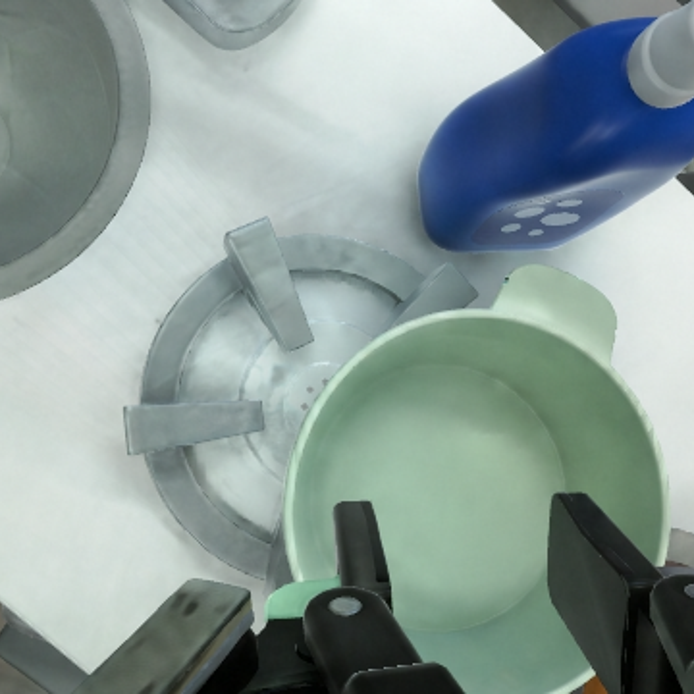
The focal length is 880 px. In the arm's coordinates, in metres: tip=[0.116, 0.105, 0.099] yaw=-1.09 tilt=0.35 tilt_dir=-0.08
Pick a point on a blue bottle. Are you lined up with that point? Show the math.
Blue bottle: pixel (486, 189)
Spot straight below the gripper: (310, 489)
Offset right in the image ~ 0.060 m
Offset up in the image ~ 0.098 m
Image right, in the arm's axes = (cos(yaw), sin(yaw)) = (cos(-1.09), sin(-1.09)) = (0.462, -0.887)
Image up, in the arm's axes = (-sin(yaw), cos(yaw)) = (0.887, 0.462)
Move = offset right * image right + offset up * image up = 0.060 * (0.462, -0.887) + 0.098 * (0.887, 0.462) = (0.115, -0.008) m
Goal = tip + move = (0.116, 0.105) + (0.115, -0.008) = (0.231, 0.097) m
Length of the move = sqrt(0.115**2 + (-0.008)**2) = 0.115 m
Lined up (within 0.02 m)? 0.115 >= 0.02, so no
